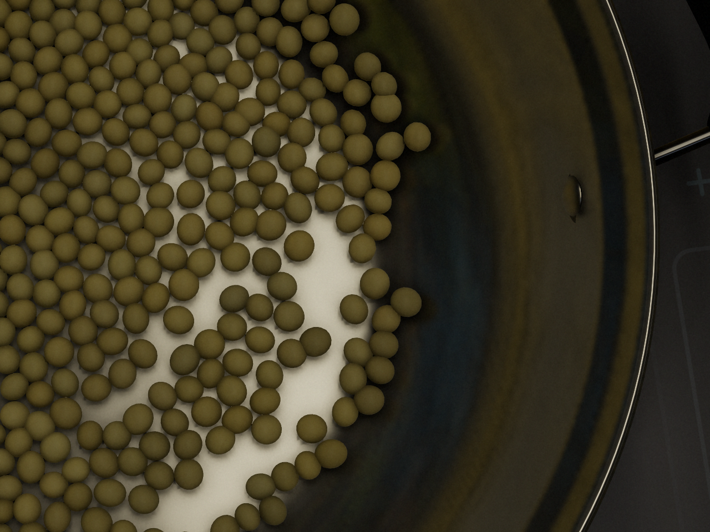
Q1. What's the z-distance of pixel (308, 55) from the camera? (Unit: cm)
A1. 58.4

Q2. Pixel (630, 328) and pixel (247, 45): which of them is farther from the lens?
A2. pixel (247, 45)

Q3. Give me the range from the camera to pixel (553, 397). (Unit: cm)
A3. 52.5

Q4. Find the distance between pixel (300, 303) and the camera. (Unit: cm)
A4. 57.5

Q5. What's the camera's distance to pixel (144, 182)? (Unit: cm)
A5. 57.4

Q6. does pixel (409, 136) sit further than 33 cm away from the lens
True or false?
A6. True.

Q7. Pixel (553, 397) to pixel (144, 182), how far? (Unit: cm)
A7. 12.0

